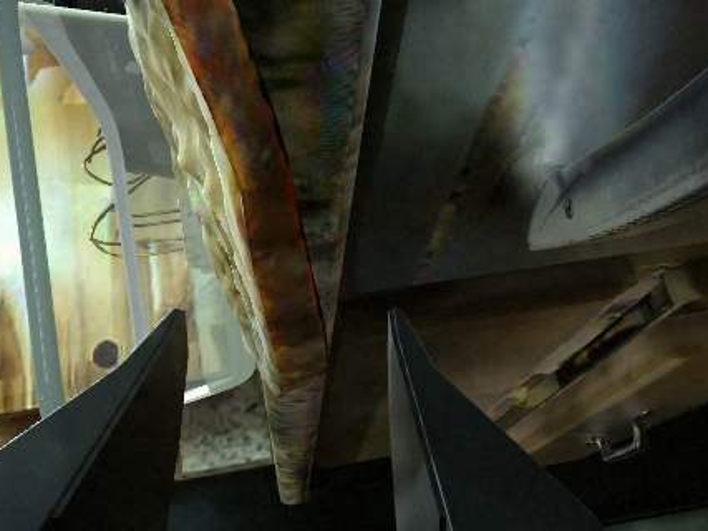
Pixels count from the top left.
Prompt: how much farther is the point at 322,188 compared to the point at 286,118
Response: 28 mm

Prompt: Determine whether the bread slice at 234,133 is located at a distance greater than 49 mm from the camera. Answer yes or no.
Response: yes

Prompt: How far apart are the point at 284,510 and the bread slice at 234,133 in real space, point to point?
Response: 779 mm

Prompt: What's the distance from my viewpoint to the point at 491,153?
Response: 221 mm

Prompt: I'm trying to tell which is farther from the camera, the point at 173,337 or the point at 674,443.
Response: the point at 674,443

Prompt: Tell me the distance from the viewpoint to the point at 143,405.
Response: 137 mm

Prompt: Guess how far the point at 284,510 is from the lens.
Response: 826 mm

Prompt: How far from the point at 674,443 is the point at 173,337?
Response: 869 mm

